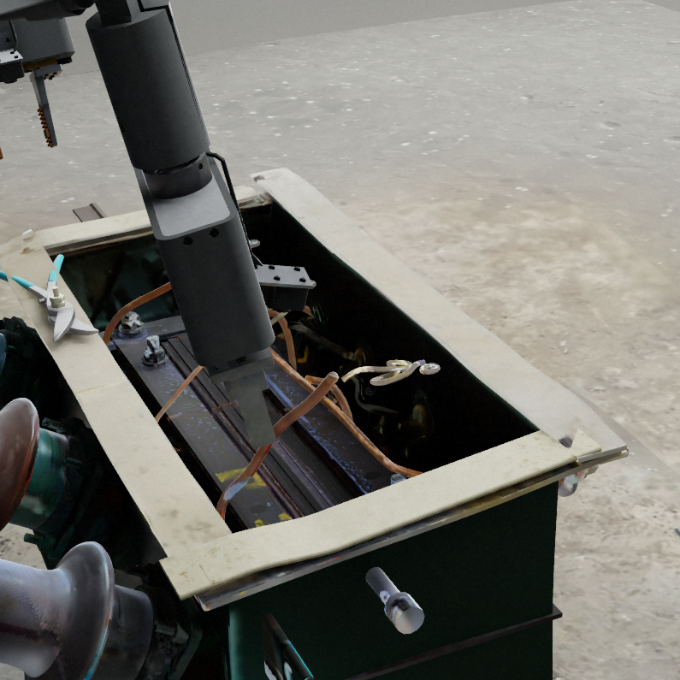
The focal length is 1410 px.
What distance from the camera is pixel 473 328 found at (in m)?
1.219

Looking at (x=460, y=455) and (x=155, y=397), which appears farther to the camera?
(x=155, y=397)

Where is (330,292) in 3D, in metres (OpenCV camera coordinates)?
(-0.010, -0.049, 1.447)

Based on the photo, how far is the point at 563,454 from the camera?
1028 millimetres

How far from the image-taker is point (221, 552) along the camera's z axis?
964 millimetres

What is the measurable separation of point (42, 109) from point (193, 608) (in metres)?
0.539

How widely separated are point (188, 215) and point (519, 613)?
1.642 feet

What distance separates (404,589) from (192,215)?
0.405 metres

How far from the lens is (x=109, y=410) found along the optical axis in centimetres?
116.2

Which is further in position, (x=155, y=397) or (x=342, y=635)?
(x=155, y=397)

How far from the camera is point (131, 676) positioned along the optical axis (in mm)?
1015

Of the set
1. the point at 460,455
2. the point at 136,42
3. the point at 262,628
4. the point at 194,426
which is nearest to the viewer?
the point at 136,42

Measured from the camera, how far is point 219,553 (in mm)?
963

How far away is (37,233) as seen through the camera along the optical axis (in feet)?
4.925

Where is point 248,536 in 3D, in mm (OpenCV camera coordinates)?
(-63, 135, 977)

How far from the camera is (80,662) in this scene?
0.973 meters

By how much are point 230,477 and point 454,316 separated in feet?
0.798

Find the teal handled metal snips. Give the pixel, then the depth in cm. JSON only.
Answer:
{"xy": [65, 309], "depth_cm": 130.8}
